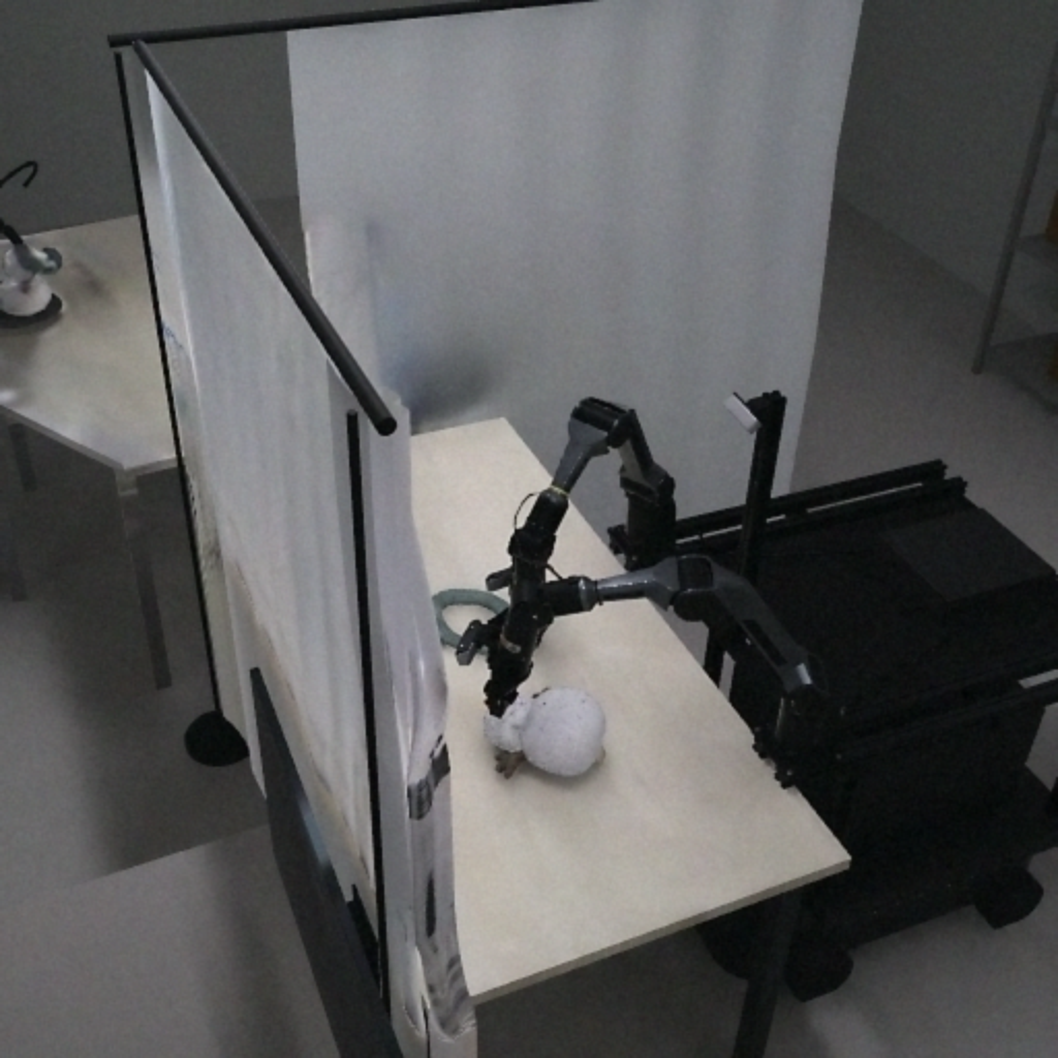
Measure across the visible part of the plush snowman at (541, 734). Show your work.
Physical size: about 19.7 cm
Edges: (492, 743), (607, 724)
Apparent size = sqrt((607 - 492)^2 + (743 - 724)^2) = 117 px
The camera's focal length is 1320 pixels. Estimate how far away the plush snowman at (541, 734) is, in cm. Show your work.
Distance from the camera = focal length * physical size / apparent size = 1320 * 19.7 / 117 = 222.3 cm
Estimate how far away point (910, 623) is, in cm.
254.7
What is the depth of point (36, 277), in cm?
339.4
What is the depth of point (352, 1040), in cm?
144.8
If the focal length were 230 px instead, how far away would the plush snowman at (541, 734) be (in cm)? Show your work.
Distance from the camera = focal length * physical size / apparent size = 230 * 19.7 / 117 = 38.7 cm
